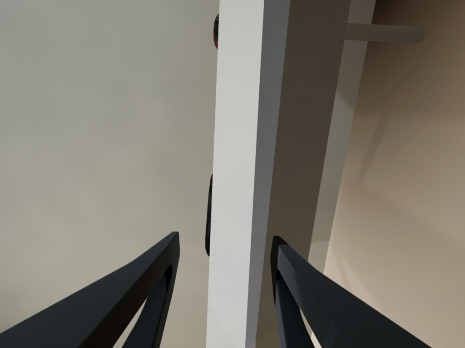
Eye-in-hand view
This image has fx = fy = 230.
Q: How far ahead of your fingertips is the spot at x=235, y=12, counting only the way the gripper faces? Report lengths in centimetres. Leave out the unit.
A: 1.8
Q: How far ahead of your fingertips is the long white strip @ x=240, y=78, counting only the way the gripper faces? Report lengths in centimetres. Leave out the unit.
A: 1.0
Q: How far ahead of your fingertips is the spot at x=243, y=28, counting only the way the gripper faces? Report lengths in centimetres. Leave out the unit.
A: 1.6
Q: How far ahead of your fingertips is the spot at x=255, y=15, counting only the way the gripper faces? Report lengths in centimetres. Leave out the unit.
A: 1.8
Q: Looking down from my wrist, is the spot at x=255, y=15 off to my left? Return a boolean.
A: false
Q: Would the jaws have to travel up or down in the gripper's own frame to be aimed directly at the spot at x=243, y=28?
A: up
